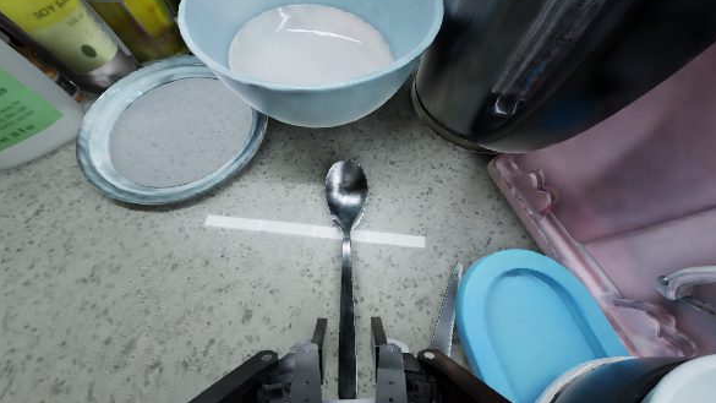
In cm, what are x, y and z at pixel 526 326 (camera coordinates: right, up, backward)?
(12.6, -9.4, -18.3)

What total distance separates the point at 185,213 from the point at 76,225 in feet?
0.316

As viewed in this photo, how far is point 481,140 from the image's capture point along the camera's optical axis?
0.651ft

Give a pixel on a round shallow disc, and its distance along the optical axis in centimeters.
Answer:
[189,119], 25.7 centimeters

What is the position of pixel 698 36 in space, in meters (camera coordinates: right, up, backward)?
(0.117, 0.057, -0.087)

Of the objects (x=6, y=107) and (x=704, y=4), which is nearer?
(x=704, y=4)

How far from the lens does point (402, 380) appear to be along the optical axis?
96 mm

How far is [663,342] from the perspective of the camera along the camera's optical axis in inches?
6.45

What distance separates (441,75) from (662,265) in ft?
0.684

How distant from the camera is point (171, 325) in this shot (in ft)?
0.581

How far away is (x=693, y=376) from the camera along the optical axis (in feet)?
0.340

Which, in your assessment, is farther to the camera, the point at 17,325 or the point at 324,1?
the point at 324,1

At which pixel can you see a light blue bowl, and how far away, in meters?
(205, 5), 0.211 meters

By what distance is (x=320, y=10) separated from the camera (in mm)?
278

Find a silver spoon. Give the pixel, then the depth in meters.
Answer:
[344,212], 0.220 meters

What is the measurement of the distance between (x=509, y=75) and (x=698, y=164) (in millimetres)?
113

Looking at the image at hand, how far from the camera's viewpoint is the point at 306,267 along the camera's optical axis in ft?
0.655

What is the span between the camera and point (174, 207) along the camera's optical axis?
0.217m

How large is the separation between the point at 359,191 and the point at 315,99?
9.1 cm

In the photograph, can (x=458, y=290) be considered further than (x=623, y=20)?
Yes
